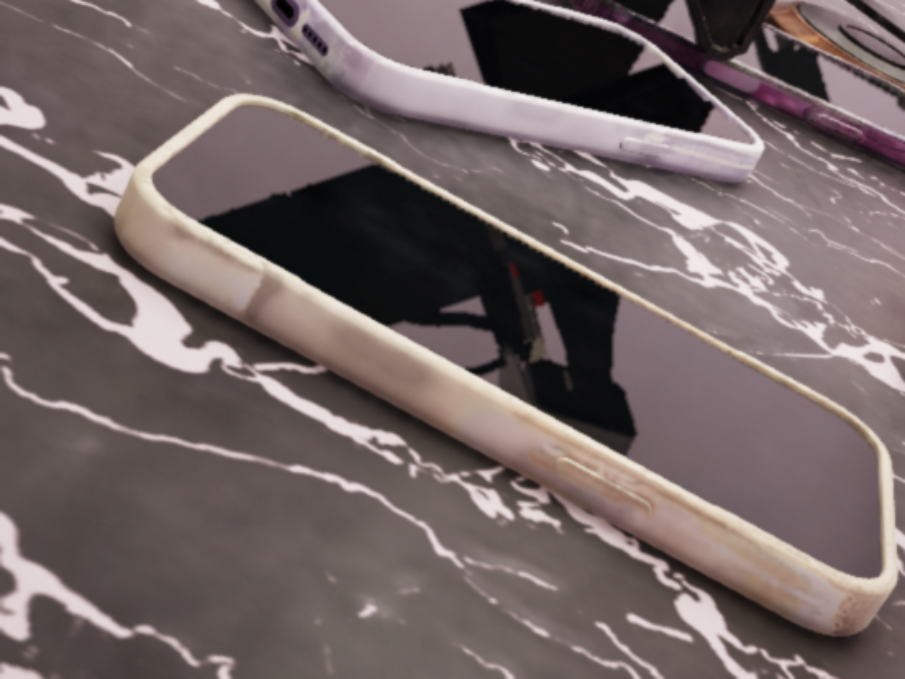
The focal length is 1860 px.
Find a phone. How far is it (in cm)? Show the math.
Pixel: (438, 355)
Edge pixels: (154, 152), (896, 557)
Span in pixels = √((896 - 154)² + (557 - 152)²) = 845 px
True span ≈ 15.1 cm
Distance = focal length · true span / span in pixels = 1860 · 15.1 / 845 = 33.2 cm
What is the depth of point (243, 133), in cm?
35.9
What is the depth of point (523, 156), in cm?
46.3
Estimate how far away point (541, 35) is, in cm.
52.2
